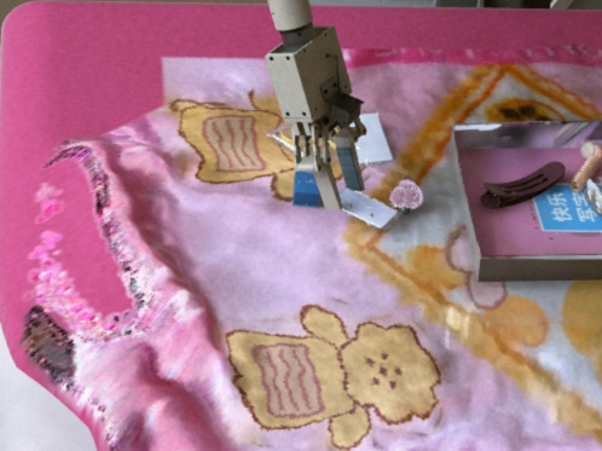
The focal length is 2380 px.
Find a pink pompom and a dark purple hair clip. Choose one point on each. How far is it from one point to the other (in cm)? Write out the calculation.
Pink pompom: pixel (410, 190), depth ≈ 266.5 cm
Dark purple hair clip: pixel (525, 190), depth ≈ 270.5 cm
Gap in the image plane ≈ 13.2 cm
Depth gap = 270.5 − 266.5 = 4.0 cm
Total distance = √(gap in the image plane² + depth gap²) = √(13.2² + 4.0²) = 13.8 cm
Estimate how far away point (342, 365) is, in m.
2.486
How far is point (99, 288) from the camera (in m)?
2.525
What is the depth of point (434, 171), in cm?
274.9
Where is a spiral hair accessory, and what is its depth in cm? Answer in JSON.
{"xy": [591, 167], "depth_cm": 274.1}
